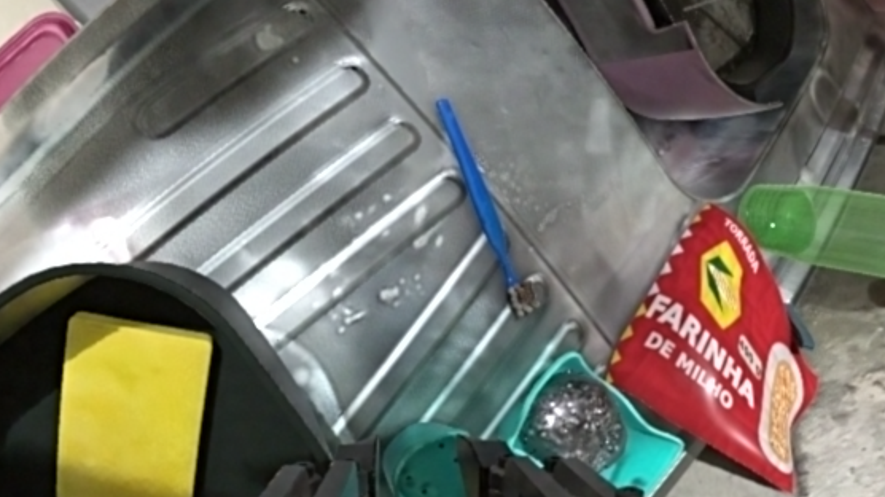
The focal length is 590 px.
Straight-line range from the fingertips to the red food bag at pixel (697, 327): 0.272 m.
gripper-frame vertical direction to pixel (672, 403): Down.
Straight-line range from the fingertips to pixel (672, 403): 0.253 m.
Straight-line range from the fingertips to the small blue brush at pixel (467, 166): 0.205 m.
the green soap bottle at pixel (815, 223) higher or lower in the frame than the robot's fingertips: Higher.
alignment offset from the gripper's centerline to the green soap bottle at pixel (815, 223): Right 0.322 m; up 0.101 m.
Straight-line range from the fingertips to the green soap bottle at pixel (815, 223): 0.370 m.
